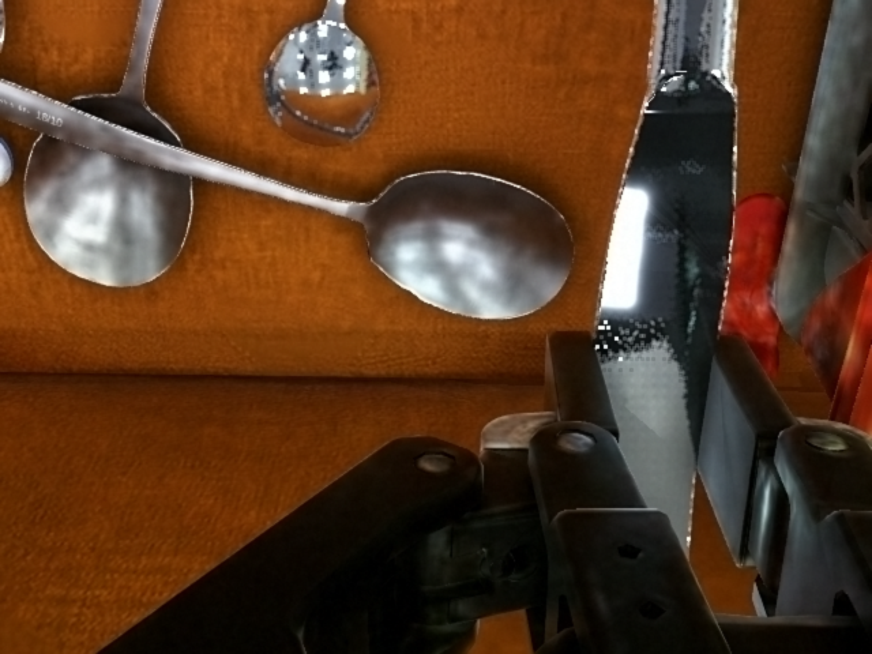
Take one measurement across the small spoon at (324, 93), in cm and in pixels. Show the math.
Actual size ≈ 4.5 cm
Edge pixels: (294, 28), (347, 142)
Size in the image = sqrt((347 - 294)^2 + (142 - 28)^2) = 126 px
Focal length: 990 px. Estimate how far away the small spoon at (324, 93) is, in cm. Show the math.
Distance = focal length * actual size / size in the image = 990 * 4.5 / 126 = 35.4 cm
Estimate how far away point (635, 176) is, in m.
0.15
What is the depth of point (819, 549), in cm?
10.9
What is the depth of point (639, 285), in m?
0.15
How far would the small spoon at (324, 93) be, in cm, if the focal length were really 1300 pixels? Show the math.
Distance = focal length * actual size / size in the image = 1300 * 4.5 / 126 = 46.4 cm
